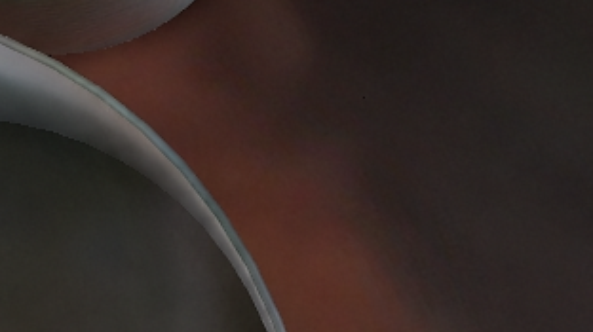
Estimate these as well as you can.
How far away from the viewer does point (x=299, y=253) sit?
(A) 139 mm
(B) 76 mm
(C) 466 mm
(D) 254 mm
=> (D) 254 mm
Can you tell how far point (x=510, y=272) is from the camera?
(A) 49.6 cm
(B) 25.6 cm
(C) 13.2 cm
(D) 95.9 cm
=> (B) 25.6 cm
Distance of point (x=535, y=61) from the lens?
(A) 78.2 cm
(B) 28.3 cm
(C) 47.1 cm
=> (B) 28.3 cm
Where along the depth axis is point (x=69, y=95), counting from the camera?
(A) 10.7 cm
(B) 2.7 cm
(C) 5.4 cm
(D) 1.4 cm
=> (A) 10.7 cm
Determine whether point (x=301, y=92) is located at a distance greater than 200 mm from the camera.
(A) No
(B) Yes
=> (B) Yes
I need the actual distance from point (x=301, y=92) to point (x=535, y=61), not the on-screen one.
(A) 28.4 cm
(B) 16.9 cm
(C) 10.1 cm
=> (C) 10.1 cm
